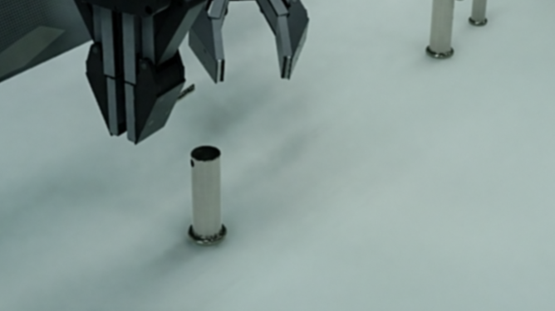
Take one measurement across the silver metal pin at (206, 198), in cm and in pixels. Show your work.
Actual size: about 6.7 cm
Endpoints: (206, 146), (206, 246)
Size in pixels = 246 - 146 = 100 px
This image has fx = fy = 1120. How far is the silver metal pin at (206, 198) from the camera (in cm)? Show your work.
Distance = focal length * actual size / size in pixels = 1120 * 6.7 / 100 = 75.0 cm
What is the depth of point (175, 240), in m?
0.750
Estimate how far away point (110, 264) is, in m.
0.725
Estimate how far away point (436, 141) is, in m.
0.877
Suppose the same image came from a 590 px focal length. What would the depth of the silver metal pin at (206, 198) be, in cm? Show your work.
Distance = focal length * actual size / size in pixels = 590 * 6.7 / 100 = 39.5 cm
